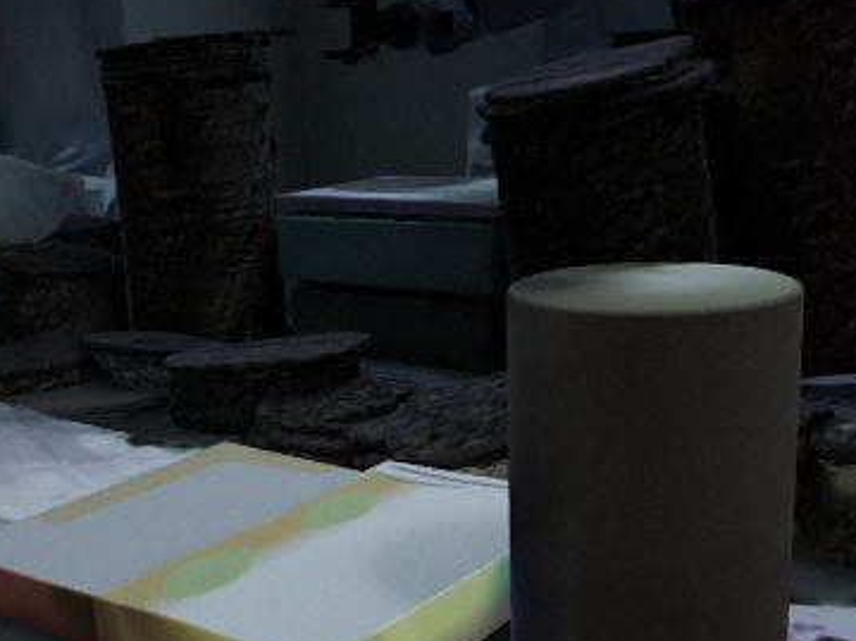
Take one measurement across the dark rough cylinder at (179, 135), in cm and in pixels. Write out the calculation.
Real span ≈ 20.1 cm
Edge pixels: (110, 142), (269, 127)
Span in pixels = √((269 − 110)² + (142 − 127)²) = 160 px
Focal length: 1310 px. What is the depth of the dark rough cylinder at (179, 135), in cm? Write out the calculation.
Depth = focal length × real span / span in pixels = 1310 × 20.1 / 160 = 164.6 cm
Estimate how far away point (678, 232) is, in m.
1.228
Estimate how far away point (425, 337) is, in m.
1.480
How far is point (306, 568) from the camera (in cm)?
80.9
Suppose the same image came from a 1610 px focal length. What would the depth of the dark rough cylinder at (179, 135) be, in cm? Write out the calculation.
Depth = focal length × real span / span in pixels = 1610 × 20.1 / 160 = 202.3 cm
